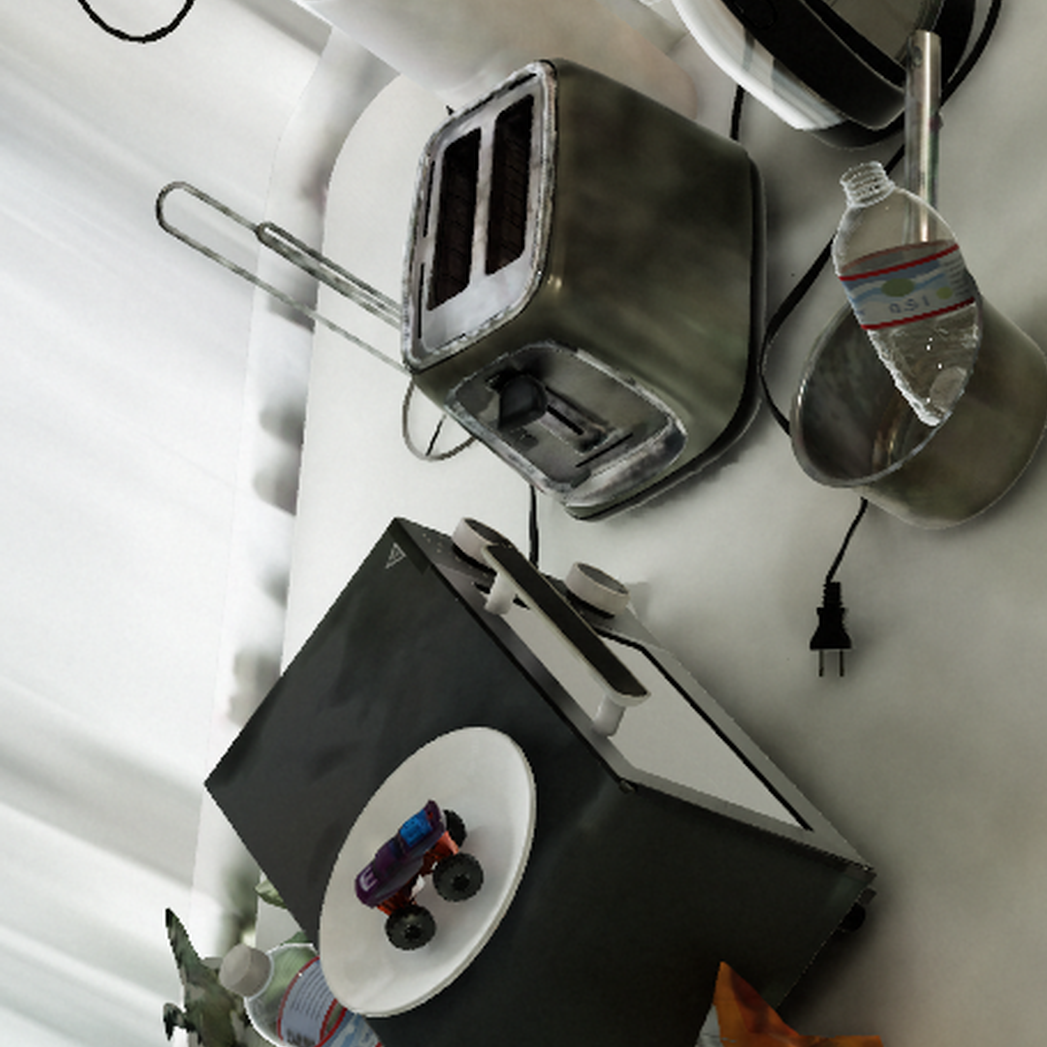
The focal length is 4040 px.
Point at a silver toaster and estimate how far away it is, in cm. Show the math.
Position in the image: (553, 233)
Edges: (583, 65), (583, 521)
Apparent size = 521 - 65 = 456 px
Real size: about 29.7 cm
Distance from the camera = focal length * real size / apparent size = 4040 * 29.7 / 456 = 263.1 cm
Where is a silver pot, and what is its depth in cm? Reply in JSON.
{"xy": [827, 417], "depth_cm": 244.9}
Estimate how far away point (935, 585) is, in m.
2.40
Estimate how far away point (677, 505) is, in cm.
261.6
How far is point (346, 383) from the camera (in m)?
2.98
